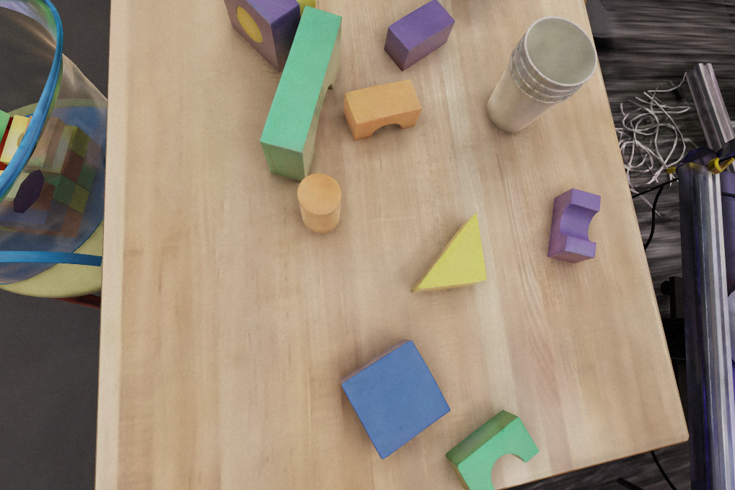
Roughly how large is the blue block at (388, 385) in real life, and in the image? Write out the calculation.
Physical size: about 7.8 cm
Endpoints: (372, 358), (417, 434)
Size in pixels = sqrt((417 - 372)^2 + (434 - 358)^2) = 88 px
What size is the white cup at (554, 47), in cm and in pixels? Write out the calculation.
Physical size: about 7.7 cm
Endpoints: (540, 18), (574, 86)
Size in pixels = sqrt((574 - 540)^2 + (86 - 18)^2) = 76 px
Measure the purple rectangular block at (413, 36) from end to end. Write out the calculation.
Physical size: about 8.5 cm
Endpoints: (388, 54), (448, 13)
Size in pixels = sqrt((448 - 388)^2 + (54 - 13)^2) = 73 px
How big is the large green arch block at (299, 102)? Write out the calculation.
Physical size: about 16.8 cm
Endpoints: (278, 175), (327, 11)
Size in pixels = sqrt((327 - 278)^2 + (175 - 11)^2) = 171 px
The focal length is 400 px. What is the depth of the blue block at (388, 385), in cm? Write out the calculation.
Depth = focal length * physical size / size in pixels = 400 * 7.8 / 88 = 35.5 cm
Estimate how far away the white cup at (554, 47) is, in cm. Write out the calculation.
Depth = focal length * physical size / size in pixels = 400 * 7.7 / 76 = 40.5 cm
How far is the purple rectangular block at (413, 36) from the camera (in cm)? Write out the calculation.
Depth = focal length * physical size / size in pixels = 400 * 8.5 / 73 = 46.6 cm
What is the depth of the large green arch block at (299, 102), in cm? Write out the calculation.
Depth = focal length * physical size / size in pixels = 400 * 16.8 / 171 = 39.3 cm
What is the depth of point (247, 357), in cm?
37.4
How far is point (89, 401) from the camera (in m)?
1.139
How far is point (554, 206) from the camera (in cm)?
48.5
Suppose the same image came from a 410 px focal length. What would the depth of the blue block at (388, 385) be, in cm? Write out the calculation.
Depth = focal length * physical size / size in pixels = 410 * 7.8 / 88 = 36.3 cm
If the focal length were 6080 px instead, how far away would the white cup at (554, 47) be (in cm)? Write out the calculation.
Depth = focal length * physical size / size in pixels = 6080 * 7.7 / 76 = 616.0 cm
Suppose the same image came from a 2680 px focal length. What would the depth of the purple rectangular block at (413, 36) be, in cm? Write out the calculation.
Depth = focal length * physical size / size in pixels = 2680 * 8.5 / 73 = 312.1 cm
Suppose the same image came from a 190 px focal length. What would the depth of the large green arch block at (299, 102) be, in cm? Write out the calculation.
Depth = focal length * physical size / size in pixels = 190 * 16.8 / 171 = 18.7 cm
